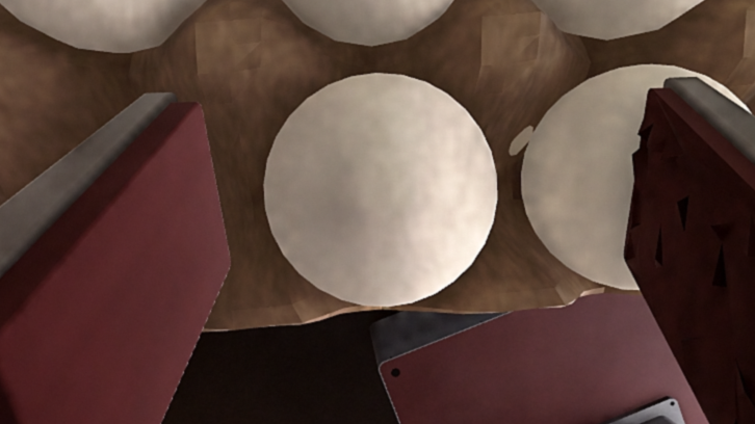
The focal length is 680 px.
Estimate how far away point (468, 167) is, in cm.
10.6
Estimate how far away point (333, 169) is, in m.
0.102
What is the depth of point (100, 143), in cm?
6.1
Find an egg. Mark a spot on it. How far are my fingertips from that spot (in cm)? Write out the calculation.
Where the fingertips would meet: pixel (419, 181), depth ≈ 7.8 cm
Egg: pixel (398, 173), depth ≈ 10.1 cm
Ahead = object depth − fingertip depth = 10.1 − 7.8 = 2.3 cm
Right of the fingertips ≈ -0.2 cm
Down from the fingertips ≈ -0.3 cm
Distance = √(ahead² + right² + down²) = √(2.3² + (-0.2)² + (-0.3)²) = 2.3 cm
